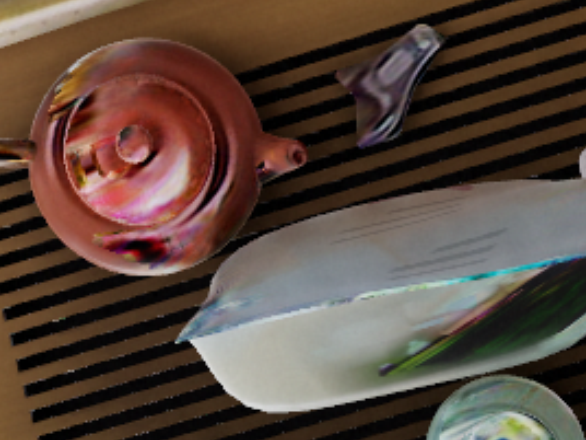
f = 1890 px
Query: Measure how far the spot at pixel (25, 36) and the tea pouch at pixel (318, 331) are from each other. Give it in inches. Tell me briefly.
Result: My estimate is 8.3 inches.
Query: Roughly how far is the spot at pixel (506, 136) from the spot at pixel (154, 423) in the actual scene? Give it in inches. Tell me briefly.
Result: Roughly 7.0 inches.
Query: Which is the closer of the two, the tea pouch at pixel (318, 331) or the spot at pixel (184, 287)? Tell me briefly.
Result: Pretty sure it's the tea pouch at pixel (318, 331).
Query: how far is it the spot at pixel (499, 283) to the spot at pixel (184, 287)
Give it in inches. Tell me briefly.
Result: My estimate is 7.5 inches.
Query: Please report the distance between the lens and the spot at pixel (499, 283). Give it in inches. Tell me briefly.
Result: 23.2 inches from the camera.
